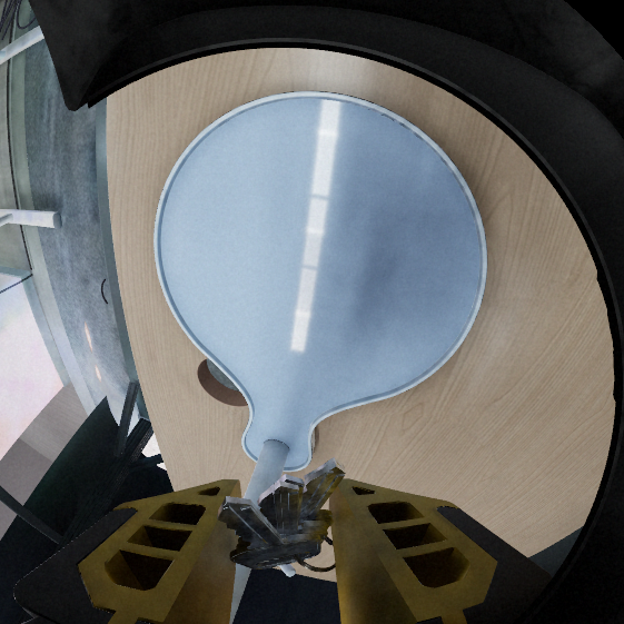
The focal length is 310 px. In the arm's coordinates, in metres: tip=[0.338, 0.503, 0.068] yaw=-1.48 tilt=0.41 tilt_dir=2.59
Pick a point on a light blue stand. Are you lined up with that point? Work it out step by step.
Light blue stand: at (348, 231)
Where the gripper would land: (328, 331)
Gap right in the image ≈ 0.005 m
Gap up in the image ≈ 0.054 m
Image right, in the arm's axes = (cos(yaw), sin(yaw)) = (cos(-1.48), sin(-1.48)) = (0.091, -0.996)
Image up, in the arm's axes = (-sin(yaw), cos(yaw)) = (0.996, 0.091)
Move = gap right × image right + gap up × image up = 0.005 × (0.091, -0.996) + 0.054 × (0.996, 0.091) = (0.054, 0.000) m
Target = tip + move = (0.338, 0.503) + (0.054, 0.000) = (0.392, 0.503) m
Length of the move = √(0.054² + 0.000²) = 0.054 m
Lined up (within 0.02 m)? 0.054 ≥ 0.02, so no
